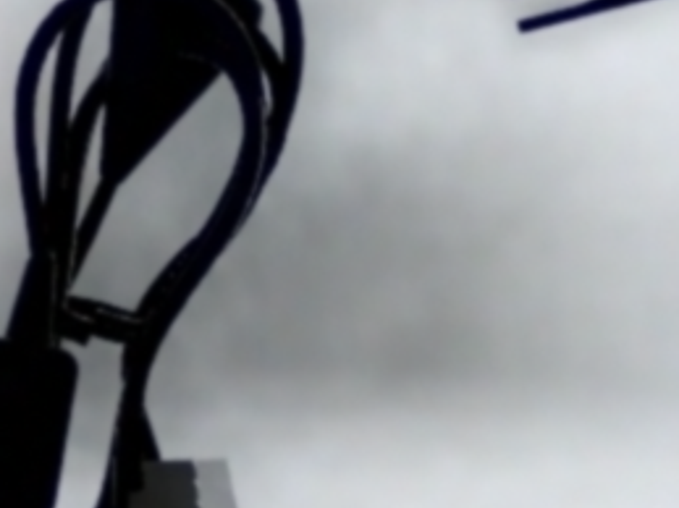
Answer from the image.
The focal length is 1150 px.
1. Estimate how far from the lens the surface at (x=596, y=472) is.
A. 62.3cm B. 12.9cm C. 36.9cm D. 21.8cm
D.
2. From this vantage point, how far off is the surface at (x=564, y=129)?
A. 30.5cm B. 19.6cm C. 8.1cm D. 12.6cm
B.
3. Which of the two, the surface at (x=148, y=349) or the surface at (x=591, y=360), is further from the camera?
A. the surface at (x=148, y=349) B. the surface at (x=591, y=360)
B.
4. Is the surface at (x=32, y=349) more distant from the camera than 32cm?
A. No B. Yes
A.
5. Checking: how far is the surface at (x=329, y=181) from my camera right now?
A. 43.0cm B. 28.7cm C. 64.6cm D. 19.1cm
D.
